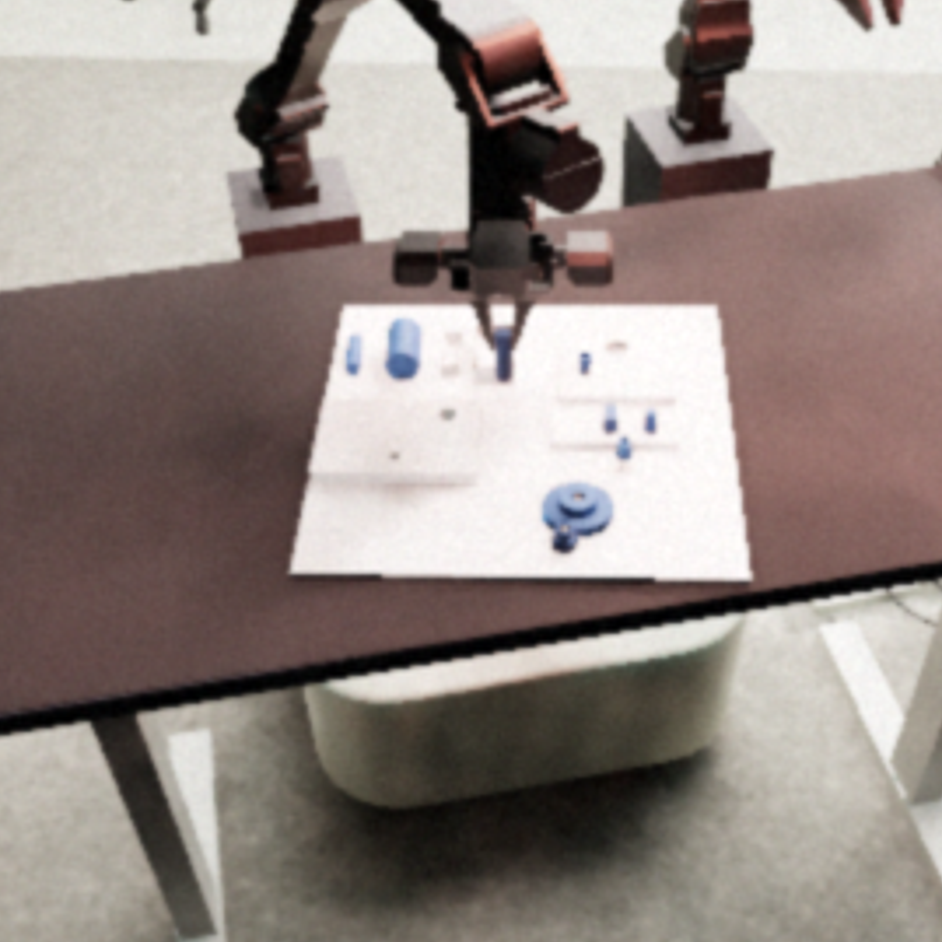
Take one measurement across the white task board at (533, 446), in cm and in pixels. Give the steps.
Actual size ~ 38.1 cm
Edges: (315, 446), (734, 446)
Apparent size = 734 - 315 = 419 px
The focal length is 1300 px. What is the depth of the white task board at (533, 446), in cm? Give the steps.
Depth = focal length * actual size / apparent size = 1300 * 38.1 / 419 = 118.2 cm
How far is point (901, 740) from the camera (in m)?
1.893
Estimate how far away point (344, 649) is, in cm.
104.2
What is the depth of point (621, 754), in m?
1.908
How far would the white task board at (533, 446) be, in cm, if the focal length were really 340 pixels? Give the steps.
Depth = focal length * actual size / apparent size = 340 * 38.1 / 419 = 30.9 cm
